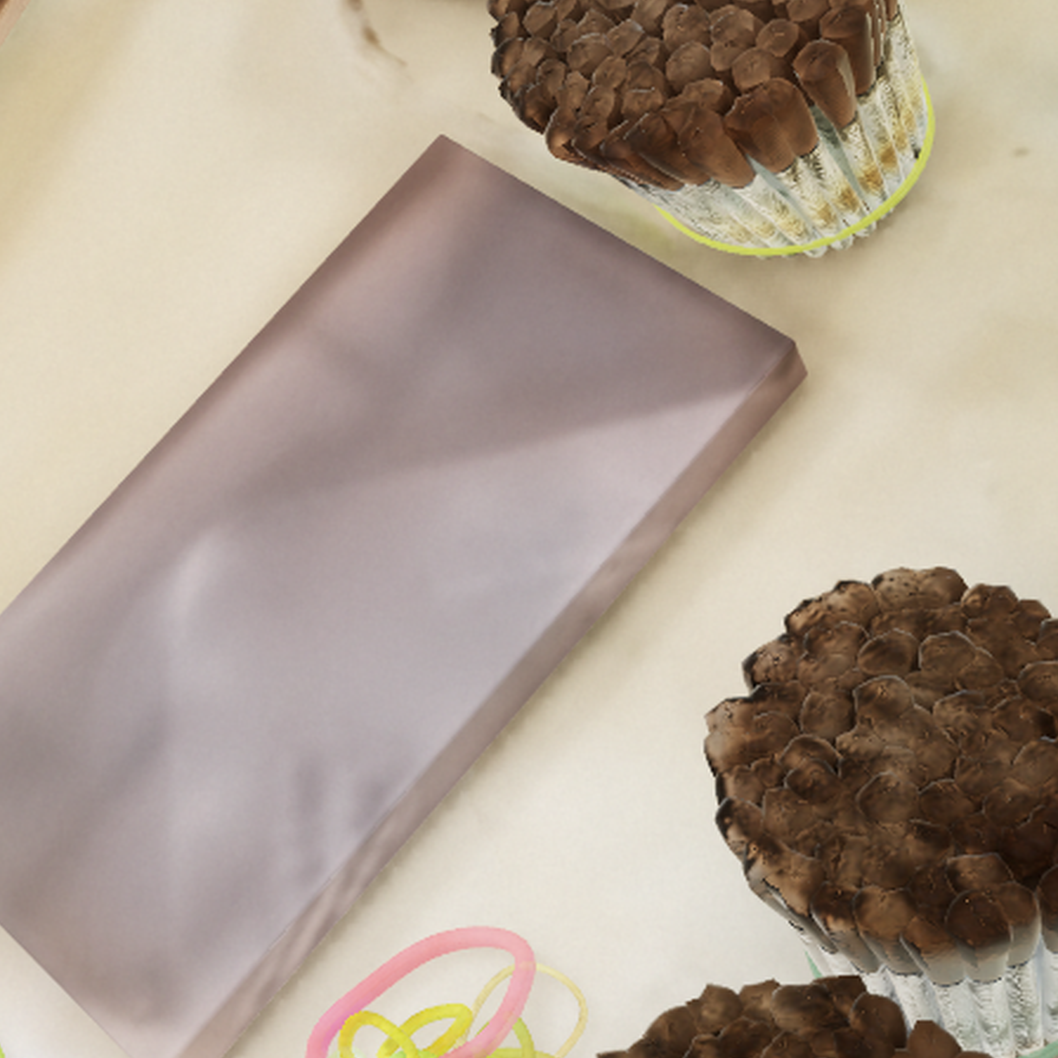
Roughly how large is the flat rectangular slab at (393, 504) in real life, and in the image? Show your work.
Real size ≈ 18.0 cm
Edge pixels: (15, 942), (623, 240)
Size in pixels = √((623 - 15)² + (942 - 240)²) = 929 px
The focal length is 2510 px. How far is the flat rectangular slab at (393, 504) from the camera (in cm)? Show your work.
Depth = focal length × real size / size in pixels = 2510 × 18.0 / 929 = 48.6 cm
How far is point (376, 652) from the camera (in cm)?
47.4
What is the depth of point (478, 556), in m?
0.477
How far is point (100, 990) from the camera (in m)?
0.458
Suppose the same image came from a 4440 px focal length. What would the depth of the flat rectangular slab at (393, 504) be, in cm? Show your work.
Depth = focal length × real size / size in pixels = 4440 × 18.0 / 929 = 86.0 cm
